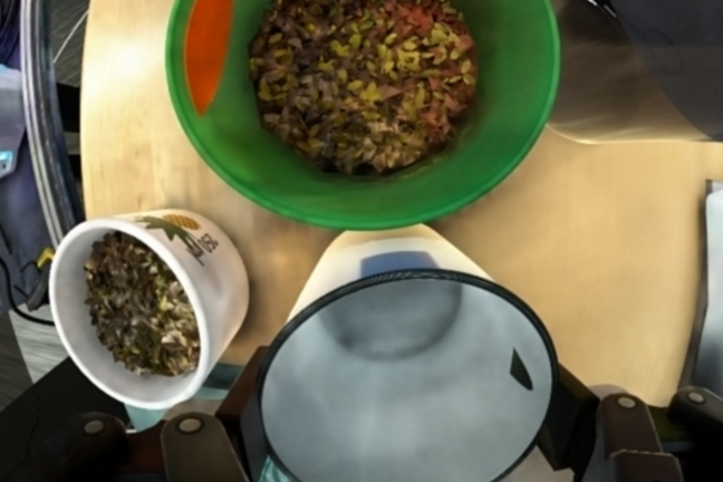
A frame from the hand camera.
The TCP reaches the small white bowl at (x=210, y=291) after a tool-frame translation of 0.066 meters left, 0.019 meters up and 0.017 meters forward.
Along where the gripper points, the separation between its tips and the green bowl at (x=200, y=54) is 0.007 meters.
The horizontal and vertical correction to target the green bowl at (x=200, y=54) is 0.065 meters left and 0.102 meters up.
